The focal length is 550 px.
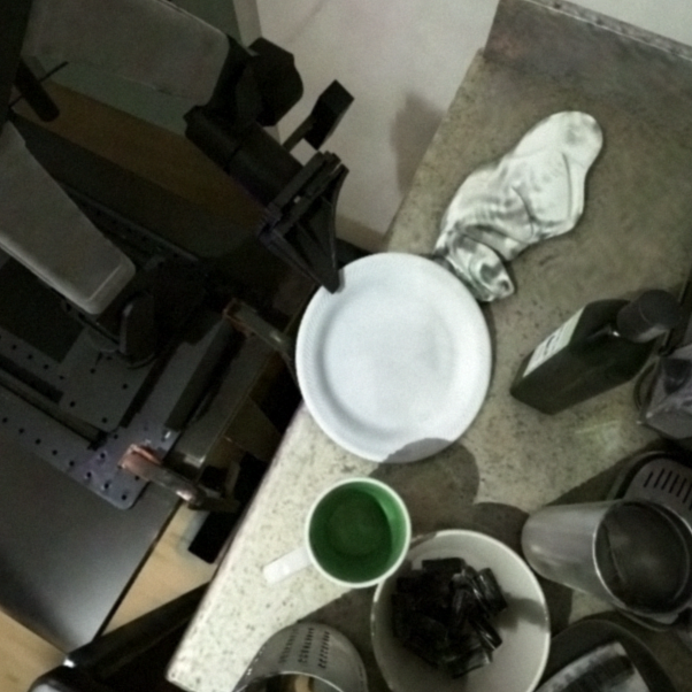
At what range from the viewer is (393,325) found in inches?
23.34

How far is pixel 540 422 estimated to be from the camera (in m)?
0.603

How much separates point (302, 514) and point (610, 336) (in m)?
0.347

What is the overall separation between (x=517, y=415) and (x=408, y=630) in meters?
0.248

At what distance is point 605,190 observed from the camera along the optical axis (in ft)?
2.256

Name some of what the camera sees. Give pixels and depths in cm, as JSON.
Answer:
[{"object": "white plate", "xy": [402, 358], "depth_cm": 59.5}, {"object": "metal utensil holder", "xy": [351, 669], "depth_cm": 44.1}, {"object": "stainless steel tumbler", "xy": [636, 558], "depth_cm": 46.3}, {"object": "dark bottle", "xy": [563, 368], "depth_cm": 47.3}, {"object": "white mug", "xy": [368, 536], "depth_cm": 56.1}]

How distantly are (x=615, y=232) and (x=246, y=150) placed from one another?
456 mm

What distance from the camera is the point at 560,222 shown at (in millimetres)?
657

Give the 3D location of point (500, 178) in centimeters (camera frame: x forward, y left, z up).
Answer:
(65.1, -18.4, 19.9)

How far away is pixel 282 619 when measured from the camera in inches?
21.50

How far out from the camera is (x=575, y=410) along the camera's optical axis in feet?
1.990

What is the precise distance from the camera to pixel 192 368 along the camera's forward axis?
24.47 inches

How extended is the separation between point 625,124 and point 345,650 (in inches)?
27.93

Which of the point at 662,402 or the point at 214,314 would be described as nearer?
the point at 662,402

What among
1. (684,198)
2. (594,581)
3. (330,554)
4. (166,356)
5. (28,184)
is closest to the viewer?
(28,184)

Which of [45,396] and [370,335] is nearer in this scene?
[370,335]

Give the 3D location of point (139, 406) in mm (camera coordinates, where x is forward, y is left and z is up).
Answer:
(609, 228, -67)

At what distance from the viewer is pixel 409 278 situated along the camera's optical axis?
0.590 meters
